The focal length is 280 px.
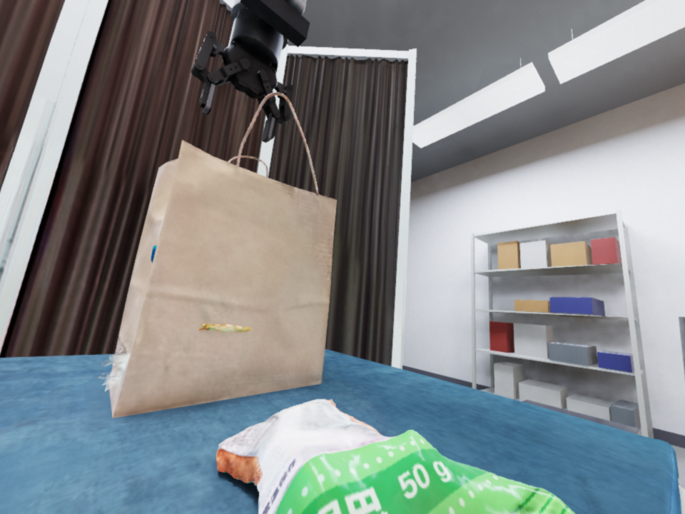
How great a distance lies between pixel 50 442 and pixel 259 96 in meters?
0.46

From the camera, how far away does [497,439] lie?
243 mm

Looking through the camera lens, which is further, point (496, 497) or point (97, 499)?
point (97, 499)

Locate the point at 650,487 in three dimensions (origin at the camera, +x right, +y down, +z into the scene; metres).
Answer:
(0.206, 0.155, 0.185)

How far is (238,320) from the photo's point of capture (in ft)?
1.01

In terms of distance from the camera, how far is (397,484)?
85 mm

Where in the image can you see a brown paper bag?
(283, 267)

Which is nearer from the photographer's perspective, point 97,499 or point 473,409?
point 97,499

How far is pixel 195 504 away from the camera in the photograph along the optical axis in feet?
0.46

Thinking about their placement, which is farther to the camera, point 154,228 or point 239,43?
point 239,43

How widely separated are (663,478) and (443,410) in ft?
0.54

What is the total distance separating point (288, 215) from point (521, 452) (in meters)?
0.33

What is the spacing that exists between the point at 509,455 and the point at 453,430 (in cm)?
4.8

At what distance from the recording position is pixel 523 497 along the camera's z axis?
0.300 ft

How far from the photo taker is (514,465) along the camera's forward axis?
7.89 inches

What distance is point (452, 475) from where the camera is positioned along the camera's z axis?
0.09 m

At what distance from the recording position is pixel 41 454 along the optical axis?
170 millimetres

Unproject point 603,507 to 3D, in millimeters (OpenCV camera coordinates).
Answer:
(151, 146, 161)
